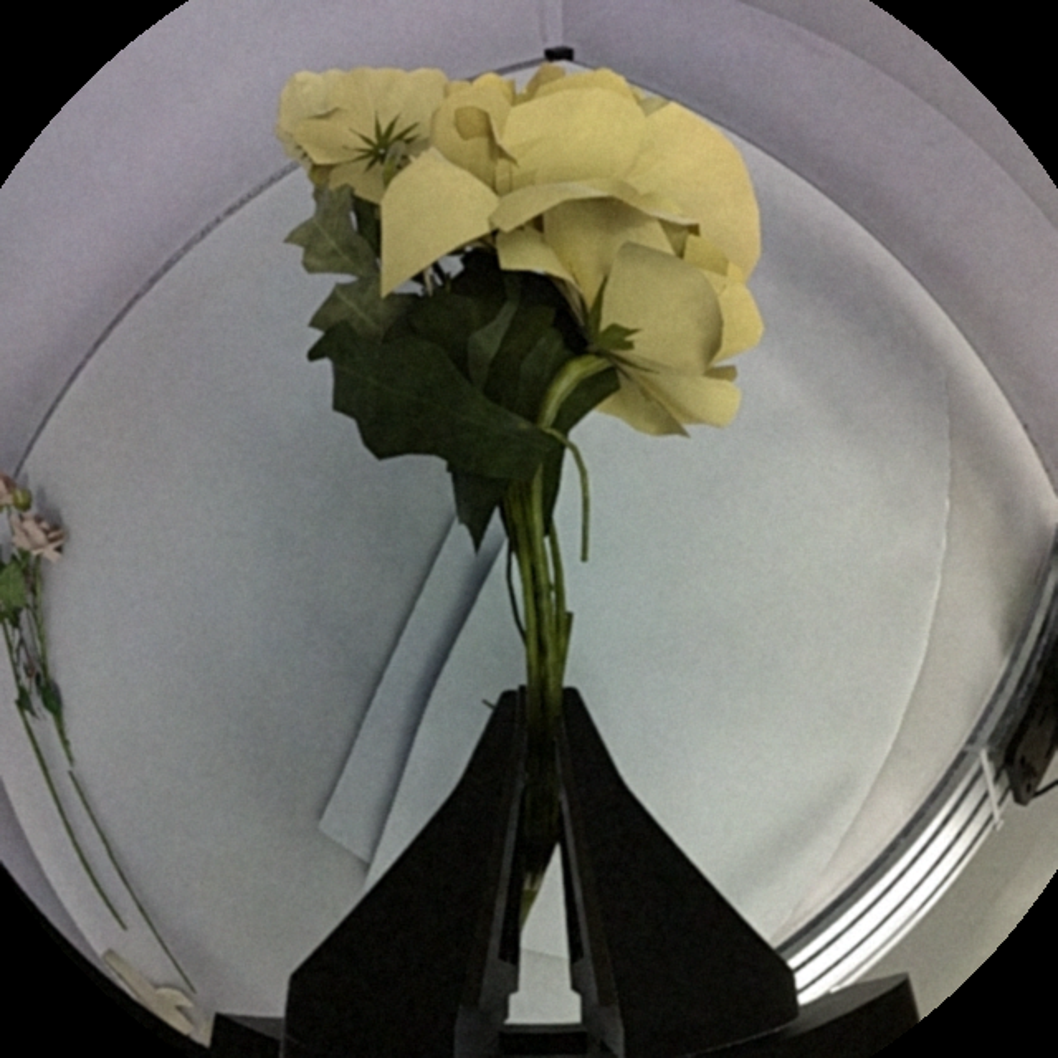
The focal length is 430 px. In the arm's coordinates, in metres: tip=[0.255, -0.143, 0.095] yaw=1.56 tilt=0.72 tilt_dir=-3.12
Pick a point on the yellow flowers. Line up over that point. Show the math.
Yellow flowers: pixel (501, 162)
Where the gripper would land: (544, 662)
Error right in the image ≈ -0.001 m
Error up in the image ≈ 0.095 m
Image right, in the arm's axes = (cos(yaw), sin(yaw)) = (cos(1.56), sin(1.56)) = (0.011, 1.000)
Image up, in the arm's axes = (-sin(yaw), cos(yaw)) = (-1.000, 0.011)
Move = error right · image right + error up · image up = -0.001 · (0.011, 1.000) + 0.095 · (-1.000, 0.011) = (-0.095, 0.000) m
New position = tip + move = (0.255, -0.143) + (-0.095, 0.000) = (0.160, -0.143) m
Length of the move = √((-0.095)² + 0.000²) = 0.095 m
Already lined up (within 0.02 m)? 0.095 ≥ 0.02, so no
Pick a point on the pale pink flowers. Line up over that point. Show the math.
Pale pink flowers: pixel (48, 538)
Where the gripper would land: (544, 662)
Error right in the image ≈ -0.395 m
Error up in the image ≈ 0.062 m
Image right, in the arm's axes = (cos(yaw), sin(yaw)) = (cos(1.56), sin(1.56)) = (0.011, 1.000)
Image up, in the arm's axes = (-sin(yaw), cos(yaw)) = (-1.000, 0.011)
Move = error right · image right + error up · image up = -0.395 · (0.011, 1.000) + 0.062 · (-1.000, 0.011) = (-0.066, -0.394) m
New position = tip + move = (0.255, -0.143) + (-0.066, -0.394) = (0.189, -0.537) m
Length of the move = √((-0.066)² + (-0.394)²) = 0.399 m
Already lined up (within 0.02 m)? 0.399 ≥ 0.02, so no
